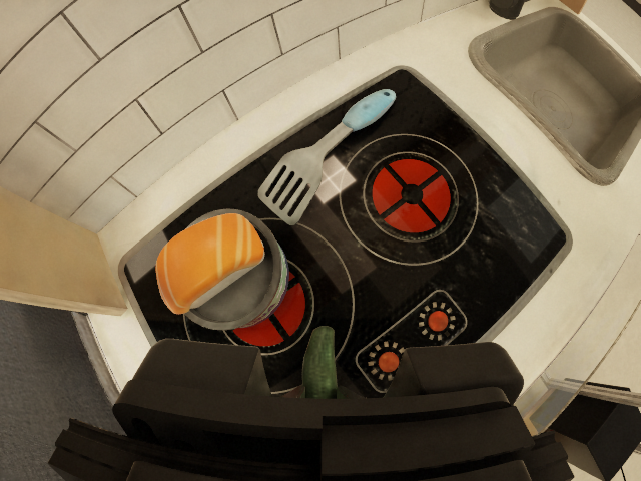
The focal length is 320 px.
How far from the camera would you say pixel x=527, y=324 is in inches? A rough figure will do.
The z-distance from the camera to pixel x=527, y=324 is 7 inches.

How far is pixel x=28, y=386 from where the picture was taken in inches? A rough figure will do.
The distance between the lens and pixel x=28, y=386 is 8 inches.

Is it the case that the green vegetable at x=323, y=370 is closer to the camera than the spatula at x=311, y=166? (Y/N)
Y

